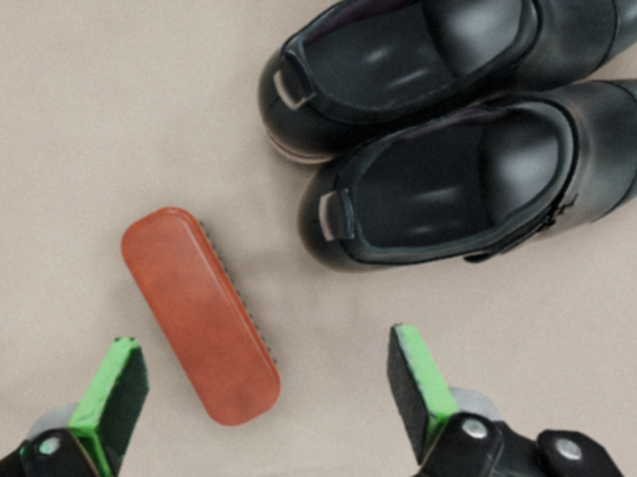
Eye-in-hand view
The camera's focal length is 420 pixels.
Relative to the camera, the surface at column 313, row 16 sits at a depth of 28.9 centimeters.
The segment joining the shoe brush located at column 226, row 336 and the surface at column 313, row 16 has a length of 22.1 centimeters.
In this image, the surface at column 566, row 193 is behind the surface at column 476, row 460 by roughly 12.6 centimeters.
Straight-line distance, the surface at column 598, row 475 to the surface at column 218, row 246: 23.3 centimeters.
